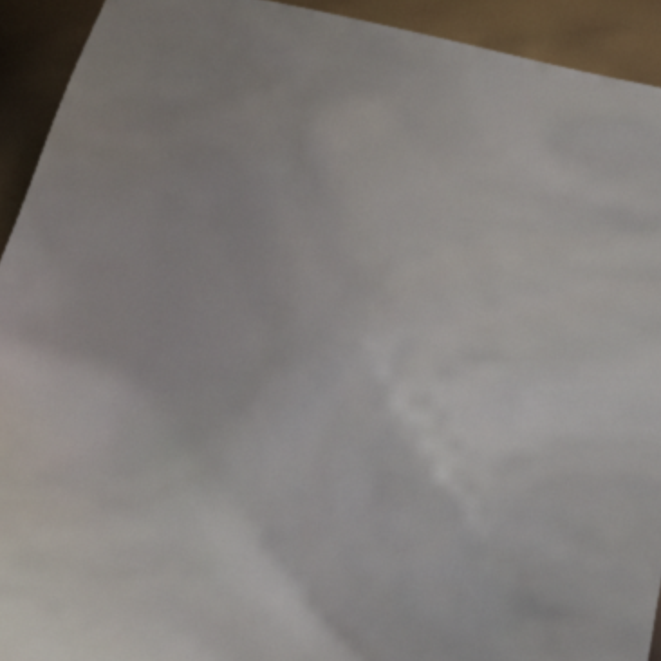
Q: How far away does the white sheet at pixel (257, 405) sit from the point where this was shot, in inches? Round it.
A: The white sheet at pixel (257, 405) sits 9 in from the camera.
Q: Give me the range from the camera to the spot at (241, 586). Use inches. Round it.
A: The spot at (241, 586) has a depth from the camera of 9 in.
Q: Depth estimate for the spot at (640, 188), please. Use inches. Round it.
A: The camera sees the spot at (640, 188) at a depth of 10 in.
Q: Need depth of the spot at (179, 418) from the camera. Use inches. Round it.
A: The distance between the camera and the spot at (179, 418) comes out to 9 in.
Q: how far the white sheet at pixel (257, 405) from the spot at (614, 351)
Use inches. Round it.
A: A straight line from the white sheet at pixel (257, 405) to the spot at (614, 351) would be 3 in long.
